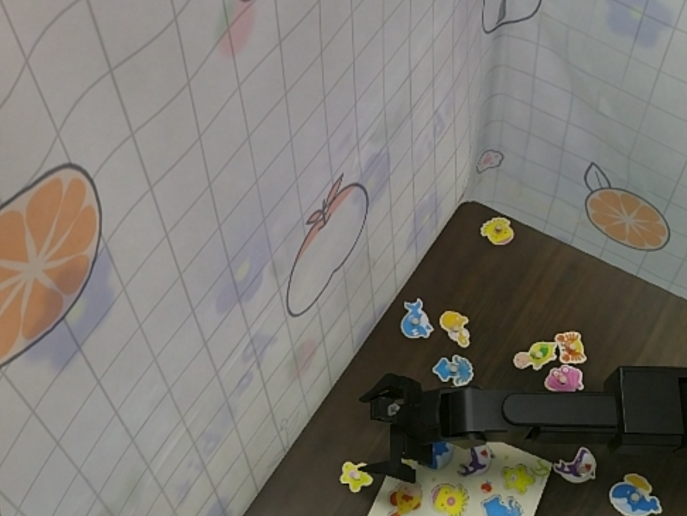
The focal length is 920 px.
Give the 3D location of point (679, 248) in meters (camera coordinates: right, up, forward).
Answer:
(0.634, 0.018, 1.738)

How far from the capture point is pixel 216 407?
1.145 m

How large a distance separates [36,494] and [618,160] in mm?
1213

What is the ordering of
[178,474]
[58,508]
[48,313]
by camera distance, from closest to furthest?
[48,313] < [58,508] < [178,474]

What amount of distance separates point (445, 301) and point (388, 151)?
0.348m

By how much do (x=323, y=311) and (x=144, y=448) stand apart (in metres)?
0.389

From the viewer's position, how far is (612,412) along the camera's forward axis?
1.180 m

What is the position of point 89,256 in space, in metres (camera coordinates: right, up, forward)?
(-0.209, 0.001, 0.761)

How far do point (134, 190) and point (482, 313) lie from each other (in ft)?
2.842

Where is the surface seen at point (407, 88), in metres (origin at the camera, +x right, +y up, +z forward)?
(0.089, 0.233, 1.284)

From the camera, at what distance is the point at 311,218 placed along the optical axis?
3.840 ft

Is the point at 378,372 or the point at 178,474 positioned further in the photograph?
the point at 378,372

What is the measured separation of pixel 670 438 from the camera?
1.171 m

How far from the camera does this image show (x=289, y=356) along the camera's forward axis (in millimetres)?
1284

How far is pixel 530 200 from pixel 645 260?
0.846 feet

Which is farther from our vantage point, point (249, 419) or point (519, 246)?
point (519, 246)

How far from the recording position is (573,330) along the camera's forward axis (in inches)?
59.75

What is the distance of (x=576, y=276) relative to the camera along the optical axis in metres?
1.576

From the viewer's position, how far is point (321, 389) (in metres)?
1.446

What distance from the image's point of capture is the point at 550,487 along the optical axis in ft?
4.490

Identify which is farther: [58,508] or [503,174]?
[503,174]

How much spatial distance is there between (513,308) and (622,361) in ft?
0.640

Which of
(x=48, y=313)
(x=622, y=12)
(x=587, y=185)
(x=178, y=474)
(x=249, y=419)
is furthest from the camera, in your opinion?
(x=587, y=185)
